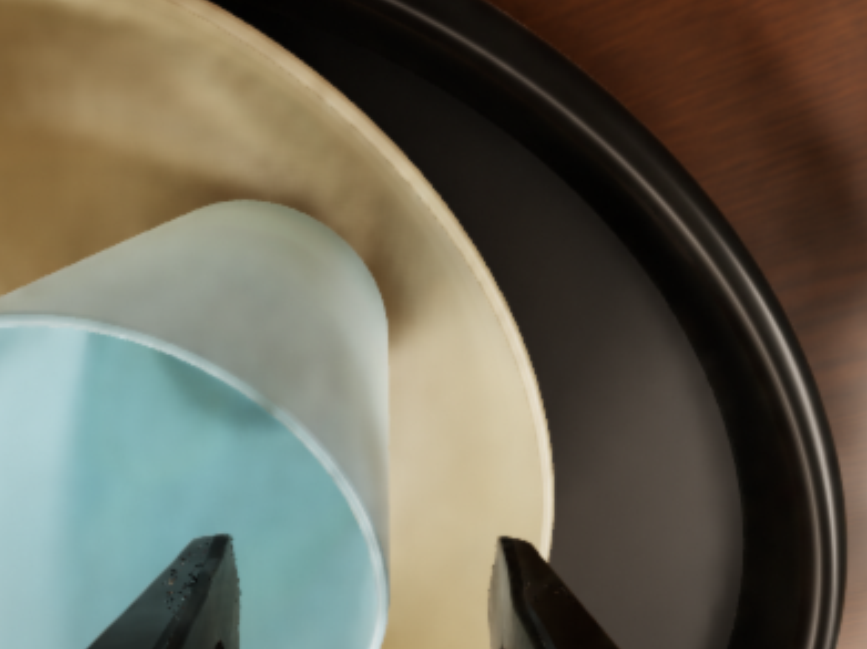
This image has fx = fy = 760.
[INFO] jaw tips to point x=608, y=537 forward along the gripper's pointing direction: 8 centimeters
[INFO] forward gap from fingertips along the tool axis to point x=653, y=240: 8 centimeters
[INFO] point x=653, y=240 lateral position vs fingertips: right by 6 centimeters
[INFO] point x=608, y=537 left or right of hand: right
